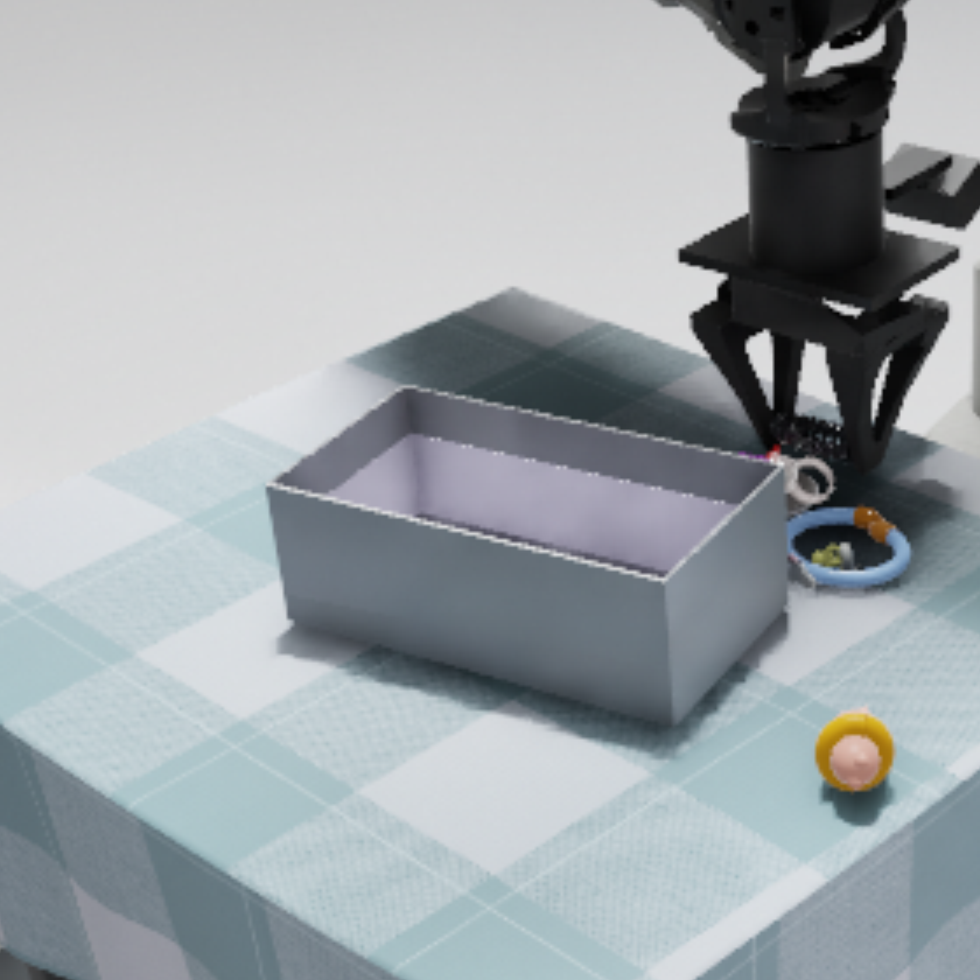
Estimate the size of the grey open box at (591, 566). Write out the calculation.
True size ≈ 21.4 cm
Opposite edges: (266, 498), (787, 608)
Size in the image = √((787 - 266)² + (608 - 498)²) = 532 px
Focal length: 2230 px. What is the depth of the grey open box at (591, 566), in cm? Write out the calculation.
Distance from the camera = focal length × true size / size in the image = 2230 × 21.4 / 532 = 89.7 cm
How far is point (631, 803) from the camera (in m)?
0.807
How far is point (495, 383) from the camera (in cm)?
111.1
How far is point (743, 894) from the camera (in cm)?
75.6
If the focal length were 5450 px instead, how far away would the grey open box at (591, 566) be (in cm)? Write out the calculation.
Distance from the camera = focal length × true size / size in the image = 5450 × 21.4 / 532 = 219.2 cm
